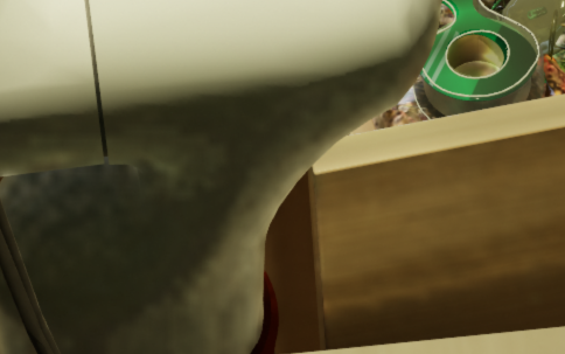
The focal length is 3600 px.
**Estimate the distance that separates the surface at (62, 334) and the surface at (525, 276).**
The distance from the surface at (62, 334) to the surface at (525, 276) is 0.41 m.

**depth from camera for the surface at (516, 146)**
The surface at (516, 146) has a depth from the camera of 1.65 m.

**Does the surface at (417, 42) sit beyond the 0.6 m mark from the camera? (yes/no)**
Yes

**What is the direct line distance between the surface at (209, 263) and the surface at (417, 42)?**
The distance separating the surface at (209, 263) and the surface at (417, 42) is roughly 0.12 m.

